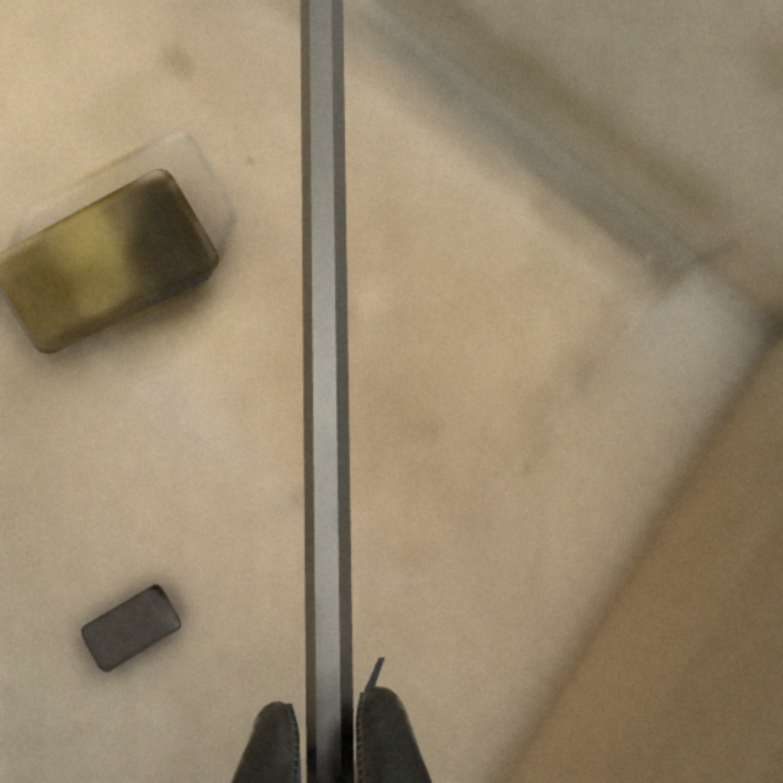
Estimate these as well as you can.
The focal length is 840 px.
Input: Please report the distance between the fingertips and the dark yellow sponge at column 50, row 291. Answer in m.
Output: 0.255 m
